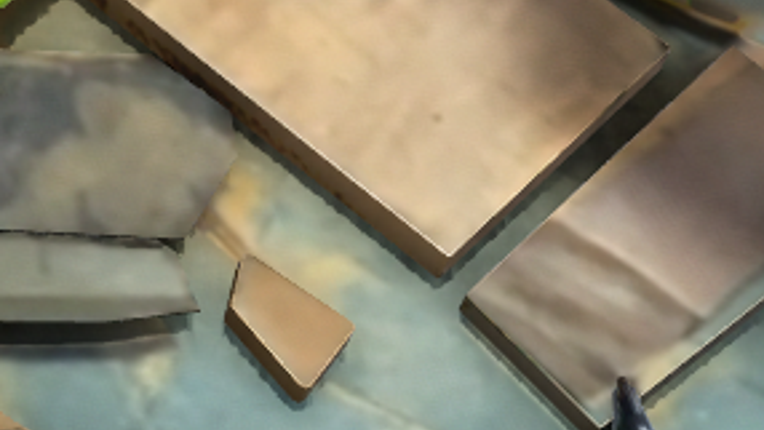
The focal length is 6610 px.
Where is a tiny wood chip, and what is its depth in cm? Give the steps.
Location: (281, 319)
Opposite edges: (230, 299), (330, 366)
Apparent span = √((330 − 230)² + (366 − 299)²) = 120 px
True span ≈ 2.4 cm
Depth = focal length × true span / apparent span = 6610 × 2.4 / 120 = 132.2 cm
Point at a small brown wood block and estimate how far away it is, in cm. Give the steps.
Location: (690, 193)
Opposite edges: (605, 163), (749, 317)
Apparent span = √((749 − 605)² + (317 − 163)²) = 211 px
True span ≈ 4.4 cm
Depth = focal length × true span / apparent span = 6610 × 4.4 / 211 = 137.8 cm
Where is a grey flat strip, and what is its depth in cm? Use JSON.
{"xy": [121, 292], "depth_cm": 128.5}
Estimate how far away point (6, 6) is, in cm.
132.4
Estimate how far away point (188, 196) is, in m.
1.30
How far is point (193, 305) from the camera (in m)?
1.29
